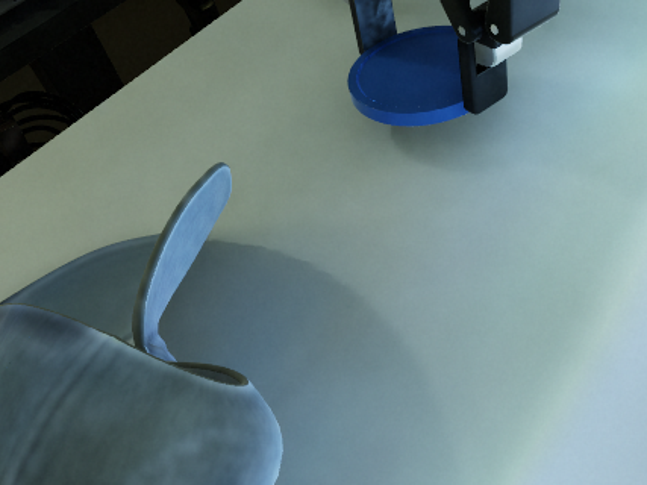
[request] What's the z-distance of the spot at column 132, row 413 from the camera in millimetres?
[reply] 129
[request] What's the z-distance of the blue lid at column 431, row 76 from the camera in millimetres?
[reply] 326
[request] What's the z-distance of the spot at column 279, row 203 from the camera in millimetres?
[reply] 328
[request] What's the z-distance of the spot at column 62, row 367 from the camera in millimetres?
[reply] 137
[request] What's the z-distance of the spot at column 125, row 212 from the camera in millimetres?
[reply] 355
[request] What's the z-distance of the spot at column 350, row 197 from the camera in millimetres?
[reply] 318
